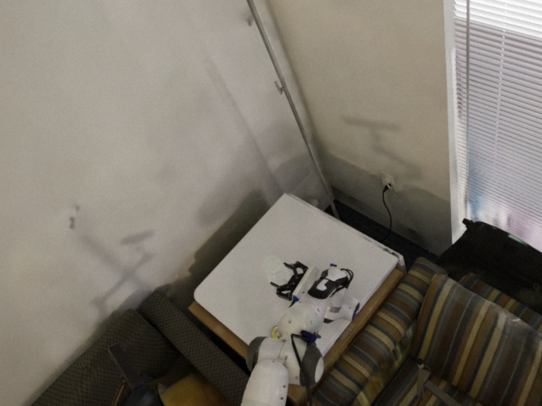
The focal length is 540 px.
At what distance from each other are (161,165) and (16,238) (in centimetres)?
58.0

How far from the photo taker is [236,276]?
221.2cm

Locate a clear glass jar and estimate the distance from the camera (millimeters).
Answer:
[274, 272], 1973 millimeters

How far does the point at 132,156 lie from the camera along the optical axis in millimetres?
1961

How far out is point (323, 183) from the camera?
231.8cm

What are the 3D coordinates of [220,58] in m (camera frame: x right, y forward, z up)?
(-0.193, 2.053, 0.549)

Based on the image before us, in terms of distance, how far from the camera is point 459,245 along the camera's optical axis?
2.24 meters

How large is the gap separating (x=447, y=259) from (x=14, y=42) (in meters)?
1.75

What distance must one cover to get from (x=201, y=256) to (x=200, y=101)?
76.9cm

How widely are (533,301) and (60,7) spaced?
6.240 ft

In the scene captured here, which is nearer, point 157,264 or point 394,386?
point 394,386

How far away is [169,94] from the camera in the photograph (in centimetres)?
195.7

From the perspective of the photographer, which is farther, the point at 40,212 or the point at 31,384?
the point at 31,384

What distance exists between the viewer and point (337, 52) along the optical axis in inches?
80.72

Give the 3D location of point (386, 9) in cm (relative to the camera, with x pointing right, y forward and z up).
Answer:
(36.1, 169.5, 60.5)

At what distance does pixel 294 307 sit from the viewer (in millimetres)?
1564

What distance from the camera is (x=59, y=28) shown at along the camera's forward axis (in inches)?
61.68

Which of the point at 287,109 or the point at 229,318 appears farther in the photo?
the point at 287,109
